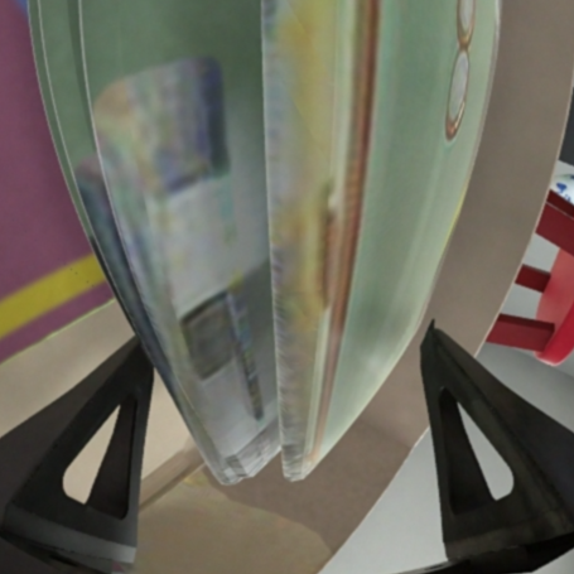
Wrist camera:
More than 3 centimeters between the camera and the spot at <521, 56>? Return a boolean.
True

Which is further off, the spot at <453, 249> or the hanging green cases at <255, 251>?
The spot at <453, 249>.

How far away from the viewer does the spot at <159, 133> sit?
About 3.0 centimeters.

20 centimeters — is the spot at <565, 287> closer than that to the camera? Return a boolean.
False

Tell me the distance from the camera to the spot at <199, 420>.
About 7.3 centimeters.

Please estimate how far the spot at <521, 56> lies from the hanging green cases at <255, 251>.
About 10.4 centimeters.

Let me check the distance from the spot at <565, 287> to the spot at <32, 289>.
About 55.2 centimeters.

